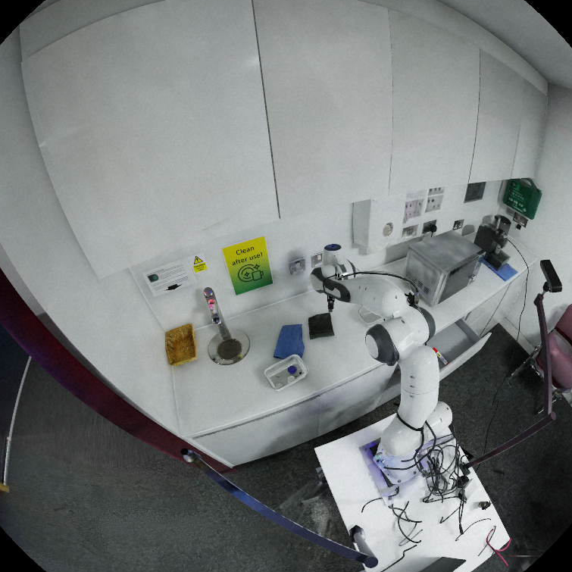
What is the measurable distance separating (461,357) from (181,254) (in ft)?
4.78

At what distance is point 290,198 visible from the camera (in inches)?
30.32

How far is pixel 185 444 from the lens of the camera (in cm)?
92.5

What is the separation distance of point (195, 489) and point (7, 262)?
6.025ft

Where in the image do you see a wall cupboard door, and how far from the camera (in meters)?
(155,151), 0.539 meters

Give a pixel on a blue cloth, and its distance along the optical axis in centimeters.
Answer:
(292,343), 119.1 centimeters

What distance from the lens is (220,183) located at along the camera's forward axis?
2.177ft

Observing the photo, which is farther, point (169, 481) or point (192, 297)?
point (169, 481)

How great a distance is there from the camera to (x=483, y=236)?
1.47 m

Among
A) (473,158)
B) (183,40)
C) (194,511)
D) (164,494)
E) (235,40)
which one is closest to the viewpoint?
(183,40)

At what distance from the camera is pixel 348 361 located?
43.45 inches

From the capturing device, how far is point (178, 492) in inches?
51.87

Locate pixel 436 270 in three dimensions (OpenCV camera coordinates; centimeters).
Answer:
(76.4, -7.7, 115.4)

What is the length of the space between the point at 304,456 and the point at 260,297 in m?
1.17

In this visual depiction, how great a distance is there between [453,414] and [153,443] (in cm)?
203.9

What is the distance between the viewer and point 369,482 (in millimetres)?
797

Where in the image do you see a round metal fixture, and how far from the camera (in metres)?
(232, 348), 1.210 metres

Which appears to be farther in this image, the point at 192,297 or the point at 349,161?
the point at 192,297

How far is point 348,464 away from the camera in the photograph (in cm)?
87.5

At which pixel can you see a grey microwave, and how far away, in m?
(451, 266), 1.129 m

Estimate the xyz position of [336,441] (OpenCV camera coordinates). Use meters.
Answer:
(0.218, 0.675, 0.962)
